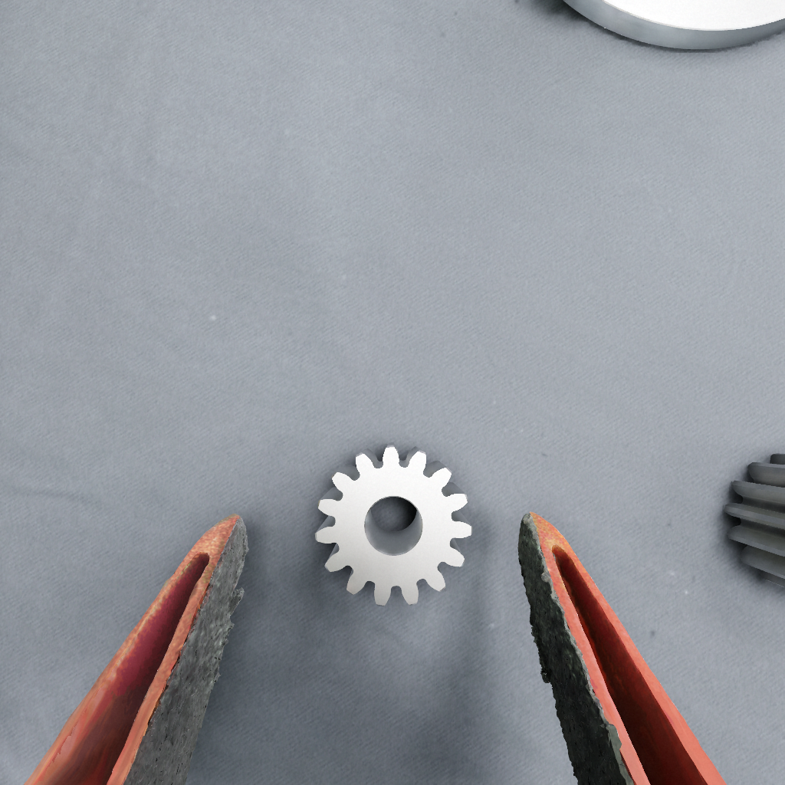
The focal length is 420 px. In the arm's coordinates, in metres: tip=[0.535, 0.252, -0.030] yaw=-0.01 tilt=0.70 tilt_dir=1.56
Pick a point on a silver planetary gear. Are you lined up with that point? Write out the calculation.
Silver planetary gear: at (347, 509)
Where the gripper would land if it went straight down: (384, 521)
Offset right in the picture ≈ -0.009 m
Offset up in the picture ≈ 0.009 m
Picture right, in the arm's axes = (cos(yaw), sin(yaw)) = (cos(-0.01), sin(-0.01)) = (1.000, -0.010)
Picture up, in the arm's axes = (-sin(yaw), cos(yaw)) = (0.010, 1.000)
Move = offset right · picture right + offset up · picture up = -0.009 · (1.000, -0.010) + 0.009 · (0.010, 1.000) = (-0.009, 0.009) m
Goal = tip + move = (0.535, 0.252) + (-0.009, 0.009) = (0.526, 0.261) m
Length of the move = √((-0.009)² + 0.009²) = 0.013 m
Lined up (within 0.02 m)? 0.013 < 0.02, so yes
